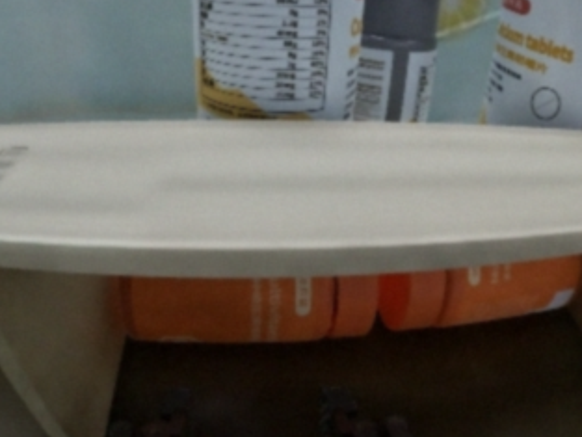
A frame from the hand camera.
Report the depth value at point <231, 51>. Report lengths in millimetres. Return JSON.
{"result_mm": 108}
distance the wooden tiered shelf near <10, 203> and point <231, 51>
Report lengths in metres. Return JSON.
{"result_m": 0.068}
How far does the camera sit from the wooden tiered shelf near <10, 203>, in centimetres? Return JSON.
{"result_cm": 7.5}
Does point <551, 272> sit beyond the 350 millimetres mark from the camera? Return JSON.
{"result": false}
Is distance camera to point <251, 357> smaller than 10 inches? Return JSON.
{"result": true}
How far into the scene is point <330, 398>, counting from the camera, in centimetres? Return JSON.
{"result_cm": 13.9}
